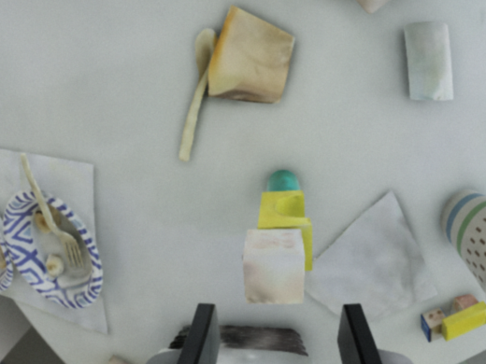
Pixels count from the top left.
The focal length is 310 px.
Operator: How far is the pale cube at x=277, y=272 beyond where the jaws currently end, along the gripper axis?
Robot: Around 2.4 centimetres
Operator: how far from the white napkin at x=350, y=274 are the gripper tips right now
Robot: Around 21.2 centimetres
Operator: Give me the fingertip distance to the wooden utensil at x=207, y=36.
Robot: Around 22.7 centimetres
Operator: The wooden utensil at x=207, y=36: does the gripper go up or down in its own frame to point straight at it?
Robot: Up
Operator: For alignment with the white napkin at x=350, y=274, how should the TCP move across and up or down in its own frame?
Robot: 7.8 centimetres right, then 9.5 centimetres down
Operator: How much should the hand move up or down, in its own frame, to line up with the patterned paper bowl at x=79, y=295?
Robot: 11.5 centimetres down
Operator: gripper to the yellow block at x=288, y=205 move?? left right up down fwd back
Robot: 0.7 centimetres right, then 1.2 centimetres up, then 9.9 centimetres forward
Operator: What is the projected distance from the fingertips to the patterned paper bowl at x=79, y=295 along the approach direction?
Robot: Around 14.2 centimetres
